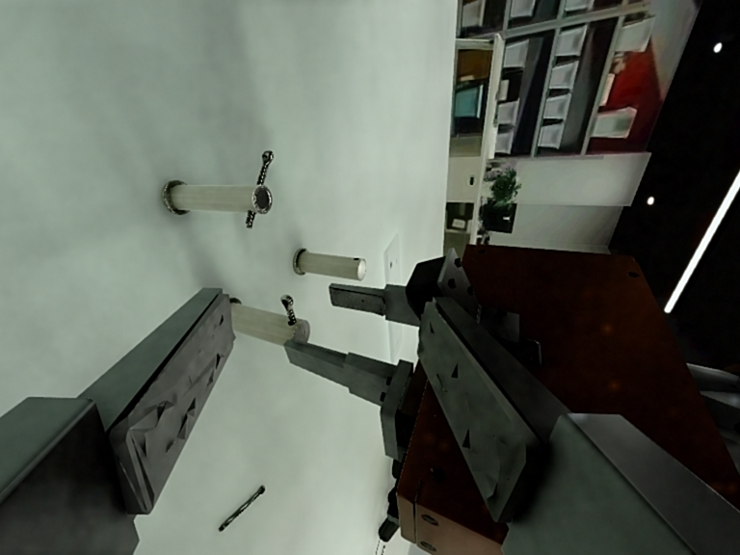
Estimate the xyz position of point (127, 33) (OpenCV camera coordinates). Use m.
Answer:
(-0.113, -0.113, 0.121)

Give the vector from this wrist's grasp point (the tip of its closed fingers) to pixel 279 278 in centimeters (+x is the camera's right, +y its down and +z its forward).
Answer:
(-7.2, -1.1, 18.2)

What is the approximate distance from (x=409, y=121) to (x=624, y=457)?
0.608m

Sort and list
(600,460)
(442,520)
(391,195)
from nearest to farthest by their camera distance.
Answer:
1. (600,460)
2. (442,520)
3. (391,195)

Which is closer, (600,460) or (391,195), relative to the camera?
(600,460)

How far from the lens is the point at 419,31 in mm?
534

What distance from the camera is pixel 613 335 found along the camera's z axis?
0.452ft

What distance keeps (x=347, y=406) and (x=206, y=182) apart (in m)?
0.391

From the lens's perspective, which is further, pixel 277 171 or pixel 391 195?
pixel 391 195

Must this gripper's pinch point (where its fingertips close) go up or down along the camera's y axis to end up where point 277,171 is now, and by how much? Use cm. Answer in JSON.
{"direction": "up", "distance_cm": 9.7}

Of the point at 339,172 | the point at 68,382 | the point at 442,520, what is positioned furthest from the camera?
the point at 339,172

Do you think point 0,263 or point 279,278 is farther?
point 279,278

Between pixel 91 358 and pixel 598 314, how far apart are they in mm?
234

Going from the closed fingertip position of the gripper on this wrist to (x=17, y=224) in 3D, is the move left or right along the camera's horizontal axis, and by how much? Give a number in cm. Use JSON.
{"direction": "left", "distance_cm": 12.4}

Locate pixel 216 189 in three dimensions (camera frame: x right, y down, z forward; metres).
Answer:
(-0.077, -0.044, 0.135)

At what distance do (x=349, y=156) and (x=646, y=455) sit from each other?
1.176 feet

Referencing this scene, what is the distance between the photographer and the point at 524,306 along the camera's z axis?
0.155m

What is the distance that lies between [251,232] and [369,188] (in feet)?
0.795

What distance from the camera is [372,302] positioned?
19.3cm

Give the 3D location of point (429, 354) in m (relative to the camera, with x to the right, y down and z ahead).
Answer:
(0.012, 0.017, 0.068)

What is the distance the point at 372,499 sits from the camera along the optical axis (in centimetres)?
70.3

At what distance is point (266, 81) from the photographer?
207 mm

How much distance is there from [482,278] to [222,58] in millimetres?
203

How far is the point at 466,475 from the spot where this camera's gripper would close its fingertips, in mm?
67

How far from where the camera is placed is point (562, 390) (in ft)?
0.388

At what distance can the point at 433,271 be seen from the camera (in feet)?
0.440

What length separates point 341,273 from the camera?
0.845 ft
